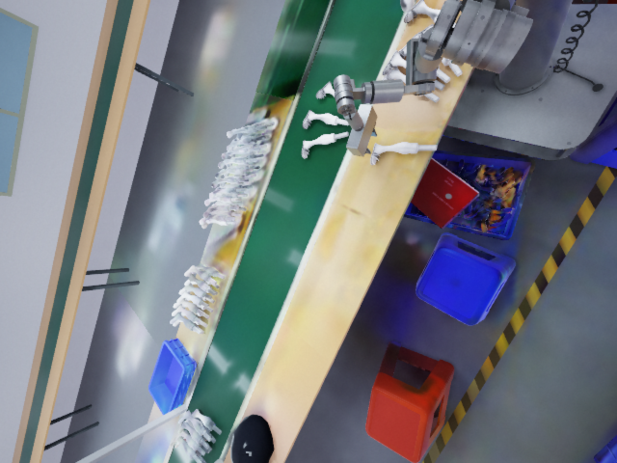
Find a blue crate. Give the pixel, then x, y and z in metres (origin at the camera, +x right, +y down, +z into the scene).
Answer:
(488, 160), at (0.974, -0.384, 1.418)

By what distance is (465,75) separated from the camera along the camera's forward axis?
916mm

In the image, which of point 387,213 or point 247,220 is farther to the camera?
point 247,220

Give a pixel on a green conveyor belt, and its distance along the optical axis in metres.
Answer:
(218, 397), 1.556 metres

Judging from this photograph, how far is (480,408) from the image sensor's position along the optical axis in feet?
4.833

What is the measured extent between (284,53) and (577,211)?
1678 millimetres

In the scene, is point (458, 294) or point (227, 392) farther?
point (227, 392)

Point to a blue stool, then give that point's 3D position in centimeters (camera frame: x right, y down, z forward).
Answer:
[463,271], at (67.5, 17.5, 114.2)

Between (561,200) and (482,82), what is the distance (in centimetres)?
72.8

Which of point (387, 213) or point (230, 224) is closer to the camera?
point (387, 213)

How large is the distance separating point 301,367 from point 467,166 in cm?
141.5

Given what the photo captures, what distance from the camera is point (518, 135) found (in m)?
1.106

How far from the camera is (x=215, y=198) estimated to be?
152.5 centimetres

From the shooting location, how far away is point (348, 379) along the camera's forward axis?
1.911m

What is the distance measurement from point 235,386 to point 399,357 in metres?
0.974

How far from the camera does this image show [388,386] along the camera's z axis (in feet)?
4.373

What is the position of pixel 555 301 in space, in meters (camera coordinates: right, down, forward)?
(1.249, 0.353, 1.322)

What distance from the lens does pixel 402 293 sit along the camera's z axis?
1730 mm

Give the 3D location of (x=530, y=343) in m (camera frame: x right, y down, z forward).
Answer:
(1.162, 0.587, 1.368)

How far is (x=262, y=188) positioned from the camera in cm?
142.0
